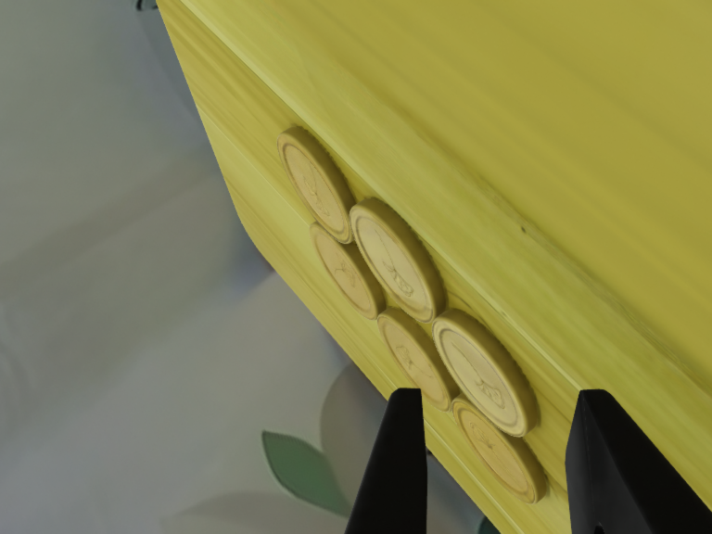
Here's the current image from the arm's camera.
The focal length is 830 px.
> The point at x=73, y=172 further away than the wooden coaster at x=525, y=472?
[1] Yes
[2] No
[1] Yes
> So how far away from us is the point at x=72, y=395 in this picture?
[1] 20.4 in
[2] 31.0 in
[2] 31.0 in
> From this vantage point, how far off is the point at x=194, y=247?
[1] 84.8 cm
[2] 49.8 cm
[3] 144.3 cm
[1] 84.8 cm
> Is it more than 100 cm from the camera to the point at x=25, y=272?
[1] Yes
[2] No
[2] No
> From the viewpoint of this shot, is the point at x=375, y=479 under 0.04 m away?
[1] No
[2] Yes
[1] No
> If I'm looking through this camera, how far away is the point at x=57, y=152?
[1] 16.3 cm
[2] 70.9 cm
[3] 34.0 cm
[2] 70.9 cm
